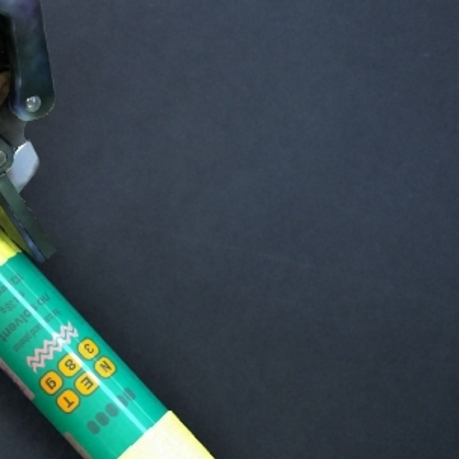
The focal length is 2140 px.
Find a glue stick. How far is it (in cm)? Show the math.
Position in the image: (15, 290)
Opposite edges: (6, 374), (75, 310)
Apparent size = √((75 - 6)² + (374 - 310)²) = 94 px
True size ≈ 2.9 cm
Depth = focal length · true size / apparent size = 2140 · 2.9 / 94 = 66.0 cm
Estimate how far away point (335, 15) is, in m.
0.71
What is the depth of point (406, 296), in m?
0.69
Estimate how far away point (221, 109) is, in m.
0.70
